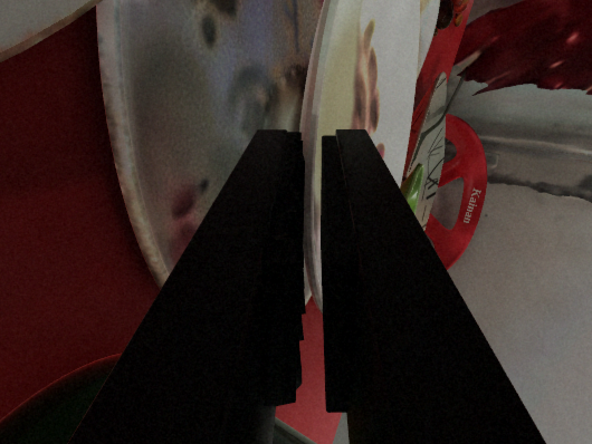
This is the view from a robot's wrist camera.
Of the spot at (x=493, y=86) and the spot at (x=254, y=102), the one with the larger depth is the spot at (x=493, y=86).
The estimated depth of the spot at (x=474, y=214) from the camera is 0.832 metres.
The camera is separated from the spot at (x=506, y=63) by 0.663 metres.
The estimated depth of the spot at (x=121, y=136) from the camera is 0.080 metres.
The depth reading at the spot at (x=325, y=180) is 0.055 metres.
